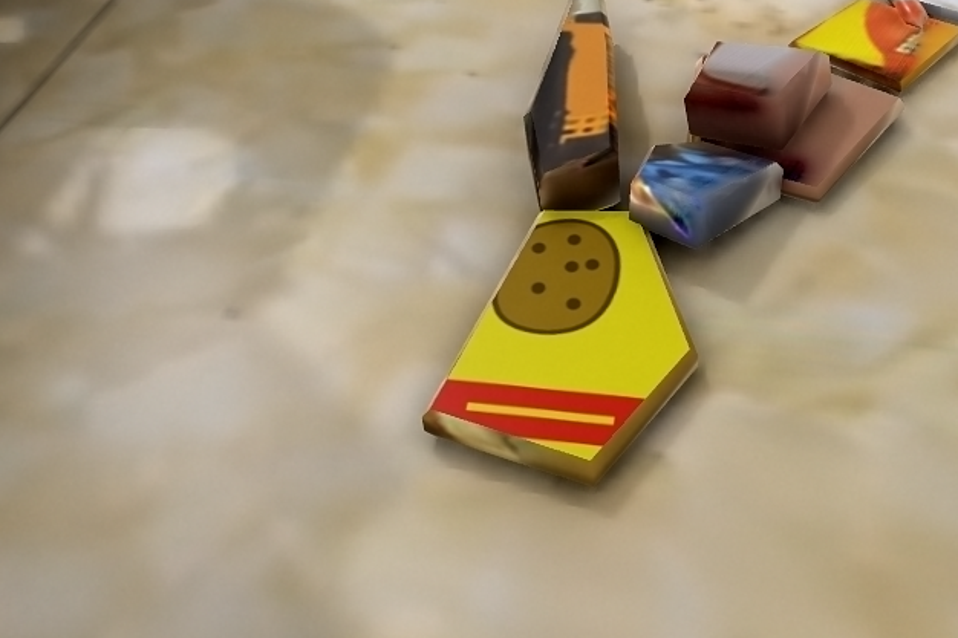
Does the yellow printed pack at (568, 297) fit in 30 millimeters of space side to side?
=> No
